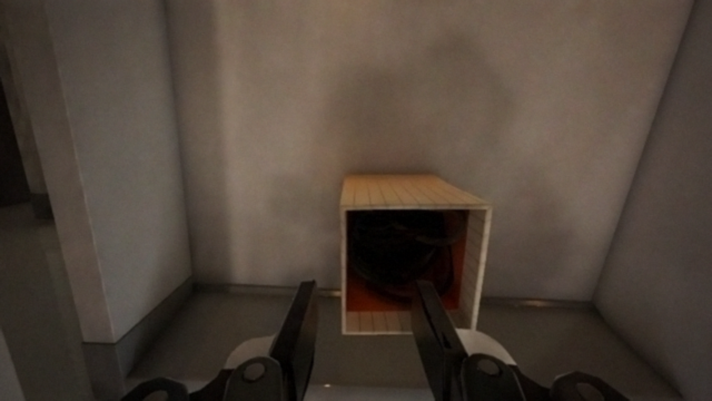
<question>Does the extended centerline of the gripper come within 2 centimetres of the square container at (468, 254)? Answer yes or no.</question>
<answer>No.</answer>
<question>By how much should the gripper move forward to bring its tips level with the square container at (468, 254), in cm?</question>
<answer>2.2 centimetres.</answer>
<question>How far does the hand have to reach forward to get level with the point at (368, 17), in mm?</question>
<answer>89 millimetres.</answer>
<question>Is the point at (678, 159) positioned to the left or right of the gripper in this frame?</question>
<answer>Right.</answer>
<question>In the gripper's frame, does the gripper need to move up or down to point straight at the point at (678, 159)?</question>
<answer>Up.</answer>
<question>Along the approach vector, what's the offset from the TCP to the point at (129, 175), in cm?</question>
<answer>4.4 centimetres.</answer>
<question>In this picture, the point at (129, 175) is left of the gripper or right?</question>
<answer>Left.</answer>
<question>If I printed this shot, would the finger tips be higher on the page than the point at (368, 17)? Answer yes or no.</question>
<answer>No.</answer>
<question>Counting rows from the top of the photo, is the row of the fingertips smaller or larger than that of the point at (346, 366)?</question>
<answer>Smaller.</answer>
